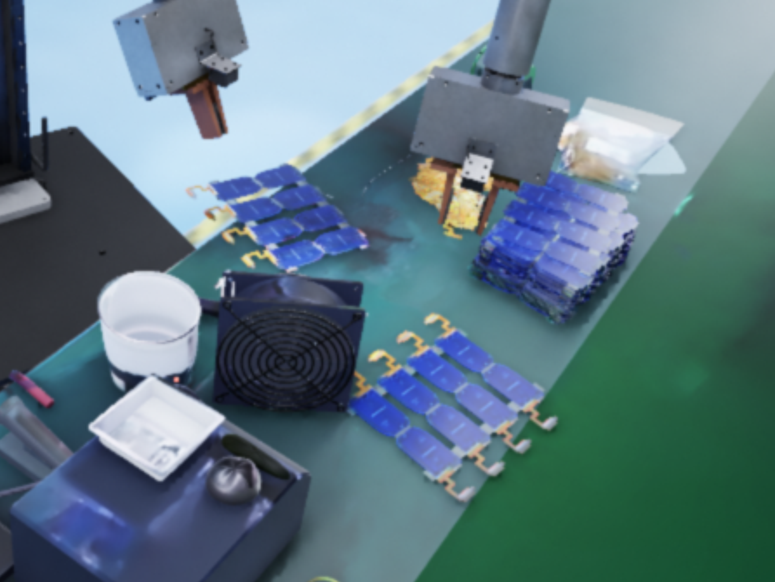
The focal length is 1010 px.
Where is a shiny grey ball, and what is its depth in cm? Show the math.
Position in the image: (221, 480)
Opposite edges: (205, 481), (260, 481)
Size in the image = 260 - 205 = 55 px
Actual size ≈ 3.8 cm
Distance from the camera = focal length * actual size / size in the image = 1010 * 3.8 / 55 = 69.8 cm
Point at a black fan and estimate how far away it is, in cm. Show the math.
Position in the image: (261, 330)
Opposite edges: (217, 339), (359, 345)
Size in the image = sqrt((359 - 217)^2 + (345 - 339)^2) = 142 px
Actual size ≈ 12.2 cm
Distance from the camera = focal length * actual size / size in the image = 1010 * 12.2 / 142 = 86.8 cm
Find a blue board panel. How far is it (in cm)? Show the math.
Position in the image: (546, 200)
Opposite edges: (514, 199), (609, 237)
Size in the image = sqrt((609 - 514)^2 + (237 - 199)^2) = 102 px
Actual size ≈ 10.8 cm
Distance from the camera = focal length * actual size / size in the image = 1010 * 10.8 / 102 = 106.9 cm
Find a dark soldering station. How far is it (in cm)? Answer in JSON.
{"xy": [108, 542], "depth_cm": 66.0}
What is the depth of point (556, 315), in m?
1.023
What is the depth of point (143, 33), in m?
1.005
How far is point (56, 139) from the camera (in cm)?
181.4
